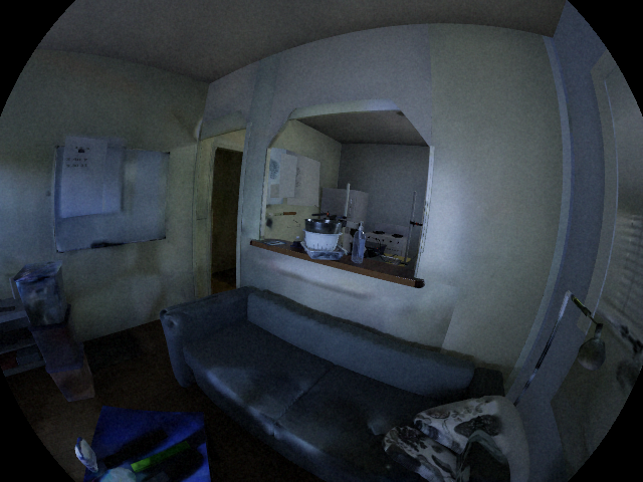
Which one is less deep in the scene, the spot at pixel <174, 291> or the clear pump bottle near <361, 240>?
the clear pump bottle near <361, 240>
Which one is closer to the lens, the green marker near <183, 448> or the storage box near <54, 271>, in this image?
the green marker
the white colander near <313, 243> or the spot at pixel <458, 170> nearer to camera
the spot at pixel <458, 170>
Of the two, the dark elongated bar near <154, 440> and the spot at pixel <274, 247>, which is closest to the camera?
the dark elongated bar near <154, 440>
